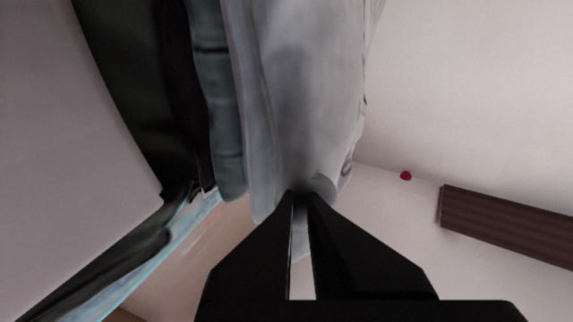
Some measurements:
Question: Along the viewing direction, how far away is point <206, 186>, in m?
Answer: The depth is 0.241 m.

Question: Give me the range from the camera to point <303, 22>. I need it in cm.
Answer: I'd estimate 8.4 cm.

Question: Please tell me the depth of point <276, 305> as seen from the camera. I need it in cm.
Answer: I'd say 4.5 cm.

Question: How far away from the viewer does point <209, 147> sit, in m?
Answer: Around 0.214 m.

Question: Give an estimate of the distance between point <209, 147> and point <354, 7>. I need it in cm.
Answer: roughly 16.8 cm

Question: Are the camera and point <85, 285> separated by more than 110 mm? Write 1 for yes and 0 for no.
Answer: 1

